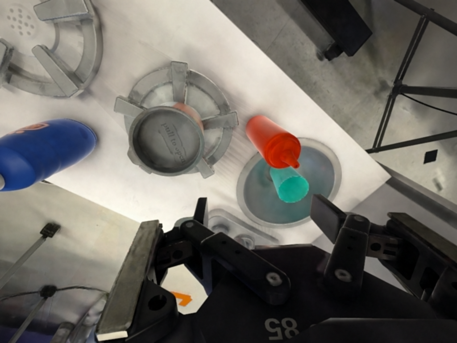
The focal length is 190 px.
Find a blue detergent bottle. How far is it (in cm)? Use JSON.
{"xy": [34, 147], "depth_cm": 17.0}
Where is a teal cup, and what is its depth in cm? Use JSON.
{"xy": [288, 176], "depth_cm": 28.8}
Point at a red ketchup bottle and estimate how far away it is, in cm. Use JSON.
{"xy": [262, 126], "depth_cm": 20.7}
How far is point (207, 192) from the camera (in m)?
0.30
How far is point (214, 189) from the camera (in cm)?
29.4
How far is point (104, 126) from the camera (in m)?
0.24
